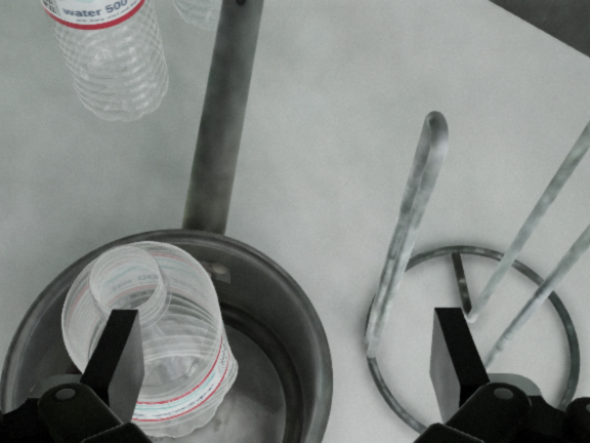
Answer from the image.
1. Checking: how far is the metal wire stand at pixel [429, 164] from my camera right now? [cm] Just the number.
24.5
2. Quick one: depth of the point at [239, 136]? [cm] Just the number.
41.3
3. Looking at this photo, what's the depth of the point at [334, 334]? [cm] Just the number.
45.4
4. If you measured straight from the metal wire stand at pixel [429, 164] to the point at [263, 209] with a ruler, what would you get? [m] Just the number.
0.254
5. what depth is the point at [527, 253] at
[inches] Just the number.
18.9
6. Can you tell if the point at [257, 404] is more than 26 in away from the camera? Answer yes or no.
no
